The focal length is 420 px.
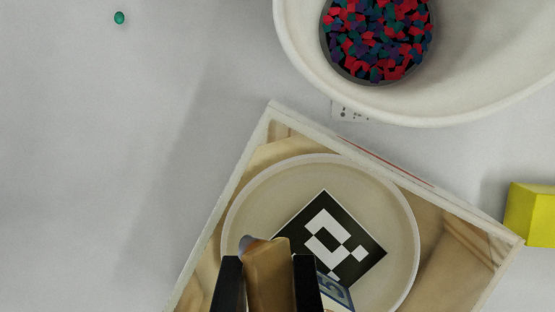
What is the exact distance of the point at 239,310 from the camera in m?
0.119

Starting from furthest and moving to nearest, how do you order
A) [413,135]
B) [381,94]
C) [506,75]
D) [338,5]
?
[413,135] > [338,5] > [381,94] > [506,75]

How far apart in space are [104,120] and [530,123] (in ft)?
0.807

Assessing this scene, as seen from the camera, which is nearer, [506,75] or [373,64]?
[506,75]

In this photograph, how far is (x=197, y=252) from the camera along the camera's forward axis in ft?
0.640

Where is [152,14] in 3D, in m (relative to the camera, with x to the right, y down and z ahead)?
(-0.069, -0.078, 0.234)

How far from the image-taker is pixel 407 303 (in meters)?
0.252

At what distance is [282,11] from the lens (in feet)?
0.409

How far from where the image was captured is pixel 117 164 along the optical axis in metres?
0.250

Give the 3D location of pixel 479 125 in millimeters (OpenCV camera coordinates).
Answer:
(116, -18, 244)

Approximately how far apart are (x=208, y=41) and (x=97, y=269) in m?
0.156

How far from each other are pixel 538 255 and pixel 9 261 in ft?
1.068

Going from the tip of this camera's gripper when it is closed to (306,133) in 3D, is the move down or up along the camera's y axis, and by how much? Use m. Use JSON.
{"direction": "up", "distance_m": 0.051}

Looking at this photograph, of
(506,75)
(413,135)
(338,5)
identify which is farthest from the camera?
(413,135)

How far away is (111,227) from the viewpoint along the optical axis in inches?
10.15

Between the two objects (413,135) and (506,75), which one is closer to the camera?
(506,75)

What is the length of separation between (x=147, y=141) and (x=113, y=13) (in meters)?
0.073

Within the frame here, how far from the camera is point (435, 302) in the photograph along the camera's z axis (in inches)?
8.94

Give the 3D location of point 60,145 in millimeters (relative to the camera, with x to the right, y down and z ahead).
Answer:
(-128, -6, 249)

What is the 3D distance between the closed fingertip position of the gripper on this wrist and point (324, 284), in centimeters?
11.5

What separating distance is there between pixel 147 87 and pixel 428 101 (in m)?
0.157

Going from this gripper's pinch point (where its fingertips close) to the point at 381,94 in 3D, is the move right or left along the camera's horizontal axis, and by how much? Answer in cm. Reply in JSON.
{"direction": "right", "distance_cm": 4.8}

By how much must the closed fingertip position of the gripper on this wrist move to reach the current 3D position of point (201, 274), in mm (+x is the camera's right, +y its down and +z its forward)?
(-44, 32, 124)

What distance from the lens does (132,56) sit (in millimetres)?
239

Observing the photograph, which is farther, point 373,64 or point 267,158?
point 267,158

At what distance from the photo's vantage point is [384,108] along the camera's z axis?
133 millimetres

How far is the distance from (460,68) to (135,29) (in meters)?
0.170
